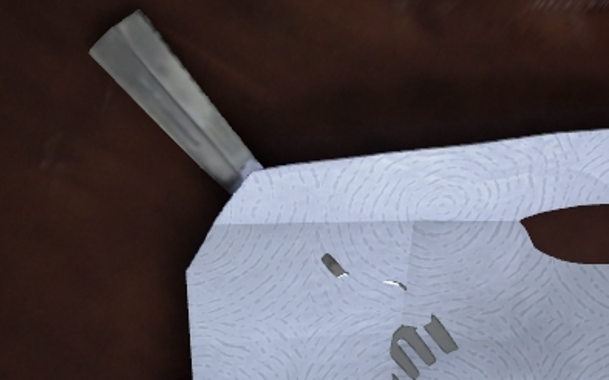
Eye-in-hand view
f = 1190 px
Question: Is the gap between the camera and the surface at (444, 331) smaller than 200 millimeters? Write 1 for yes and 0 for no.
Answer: 0

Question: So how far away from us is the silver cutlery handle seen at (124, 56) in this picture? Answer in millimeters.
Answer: 325 millimeters

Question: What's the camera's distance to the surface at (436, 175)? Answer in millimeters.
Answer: 342 millimeters

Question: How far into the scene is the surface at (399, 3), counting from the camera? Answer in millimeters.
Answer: 328 millimeters

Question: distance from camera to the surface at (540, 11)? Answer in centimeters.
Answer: 33.2 centimeters

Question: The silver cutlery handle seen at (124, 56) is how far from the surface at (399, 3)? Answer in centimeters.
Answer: 7.7 centimeters

